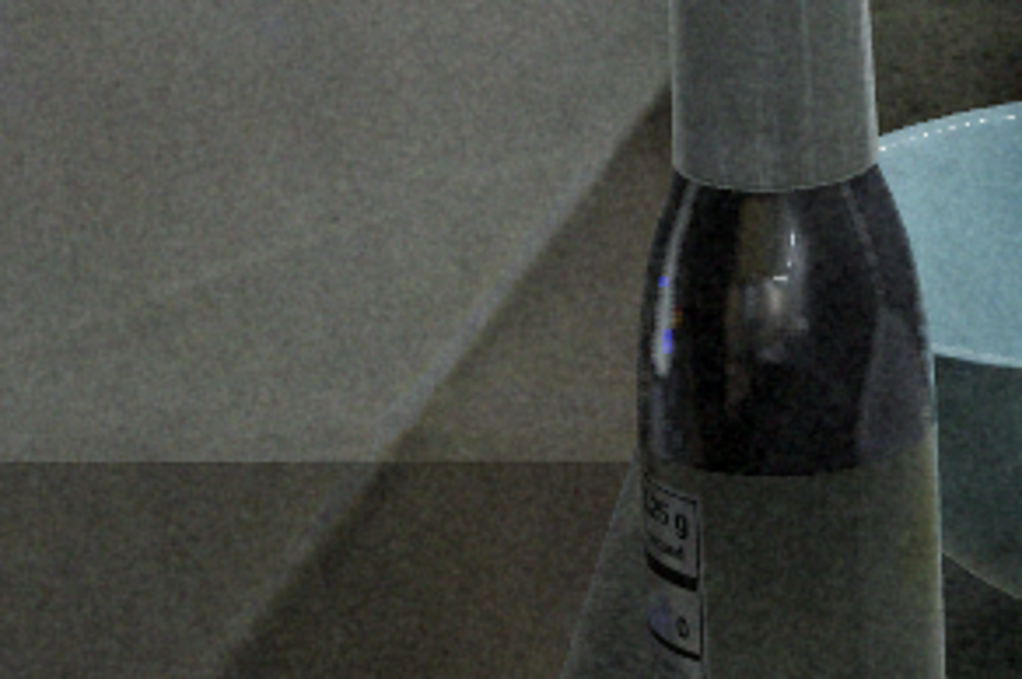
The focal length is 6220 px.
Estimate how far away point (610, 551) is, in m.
1.36
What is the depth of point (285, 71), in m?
1.91
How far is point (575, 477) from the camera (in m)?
1.94
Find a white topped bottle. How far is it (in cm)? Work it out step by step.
Location: (852, 589)
Edges: (640, 448), (937, 438)
Size in pixels = sqrt((937 - 640)^2 + (448 - 438)^2) = 297 px
Real size ≈ 5.2 cm
Depth = focal length * real size / size in pixels = 6220 * 5.2 / 297 = 108.9 cm
